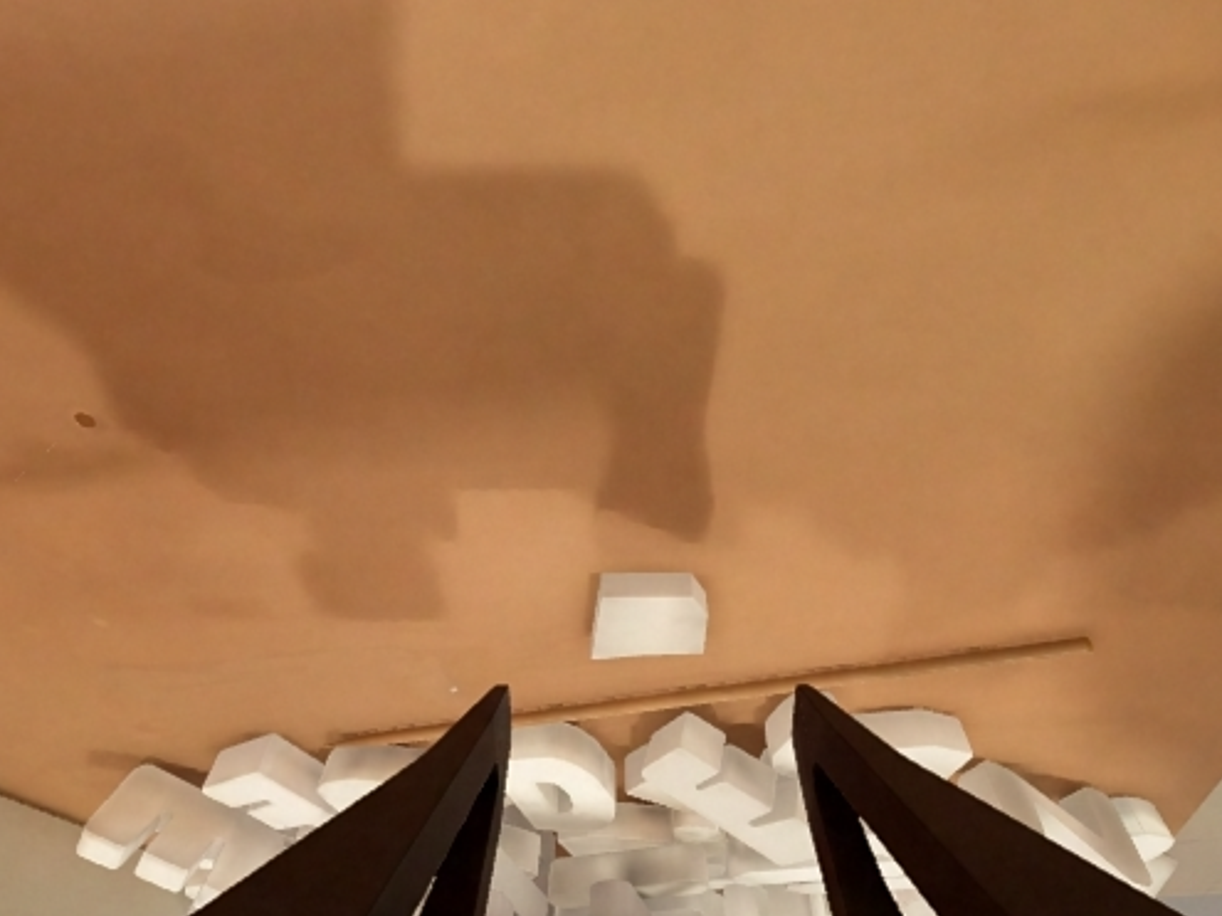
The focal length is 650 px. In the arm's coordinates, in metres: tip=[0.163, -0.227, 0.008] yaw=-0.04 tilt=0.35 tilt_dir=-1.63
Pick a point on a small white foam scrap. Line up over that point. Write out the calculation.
Small white foam scrap: pixel (645, 616)
Going straight down, the gripper lands at: (646, 548)
Offset right in the image ≈ 0.001 m
Offset up in the image ≈ -0.017 m
Image right, in the arm's axes = (cos(yaw), sin(yaw)) = (cos(-0.04), sin(-0.04)) = (0.999, -0.040)
Image up, in the arm's axes = (-sin(yaw), cos(yaw)) = (0.040, 0.999)
Move = offset right × image right + offset up × image up = 0.001 × (0.999, -0.040) + (-0.017) × (0.040, 0.999) = (0.000, -0.017) m
Target = tip + move = (0.163, -0.227) + (0.000, -0.017) = (0.163, -0.244) m
Length of the move = √(0.000² + (-0.017)²) = 0.017 m
Already lined up (within 0.02 m)? 0.017 < 0.02, so yes
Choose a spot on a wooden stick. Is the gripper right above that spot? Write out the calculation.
Wooden stick: pixel (1038, 653)
Going straight down, the gripper lands at: (646, 548)
Offset right in the image ≈ 0.116 m
Offset up in the image ≈ -0.039 m
Image right, in the arm's axes = (cos(yaw), sin(yaw)) = (cos(-0.04), sin(-0.04)) = (0.999, -0.040)
Image up, in the arm's axes = (-sin(yaw), cos(yaw)) = (0.040, 0.999)
Move = offset right × image right + offset up × image up = 0.116 × (0.999, -0.040) + (-0.039) × (0.040, 0.999) = (0.114, -0.044) m
Target = tip + move = (0.163, -0.227) + (0.114, -0.044) = (0.277, -0.271) m
Length of the move = √(0.114² + (-0.044)²) = 0.122 m
Lined up (within 0.02 m)? 0.122 ≥ 0.02, so no
